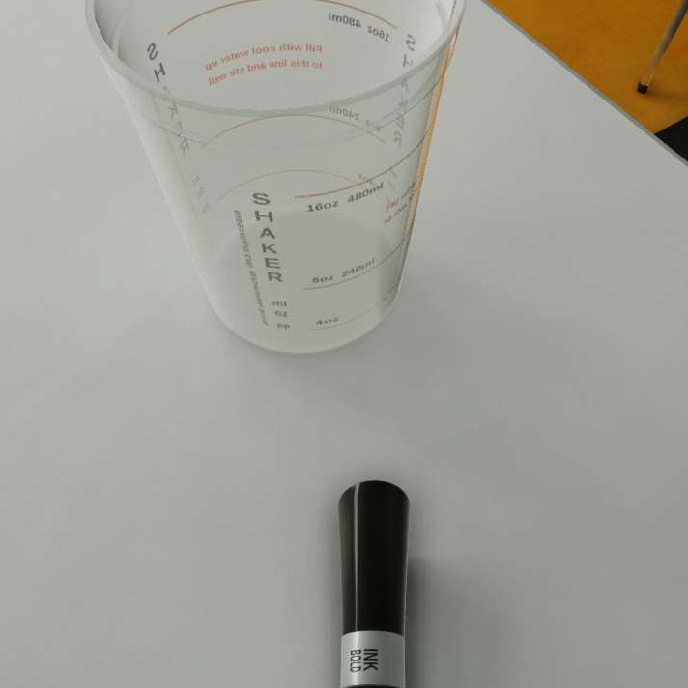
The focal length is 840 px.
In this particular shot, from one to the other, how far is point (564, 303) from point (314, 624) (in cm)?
13.7

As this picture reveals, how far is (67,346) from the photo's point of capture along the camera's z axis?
0.284 meters

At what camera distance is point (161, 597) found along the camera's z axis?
0.235 m

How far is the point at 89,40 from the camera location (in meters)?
0.378

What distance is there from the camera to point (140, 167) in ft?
1.088

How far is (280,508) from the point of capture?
0.250 metres

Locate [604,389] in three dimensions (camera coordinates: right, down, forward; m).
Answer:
(0.083, 0.015, 0.270)

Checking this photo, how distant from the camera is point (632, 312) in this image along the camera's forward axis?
0.287 metres

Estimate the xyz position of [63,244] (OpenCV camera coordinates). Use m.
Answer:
(-0.103, -0.036, 0.310)

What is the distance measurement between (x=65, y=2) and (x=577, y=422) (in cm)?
30.4

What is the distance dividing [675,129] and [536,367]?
4.162 feet

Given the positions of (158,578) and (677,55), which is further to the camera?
(677,55)

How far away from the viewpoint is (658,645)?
22.5cm

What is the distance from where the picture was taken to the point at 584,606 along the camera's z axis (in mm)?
232

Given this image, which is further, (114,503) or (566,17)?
(566,17)

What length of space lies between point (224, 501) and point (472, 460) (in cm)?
7.6
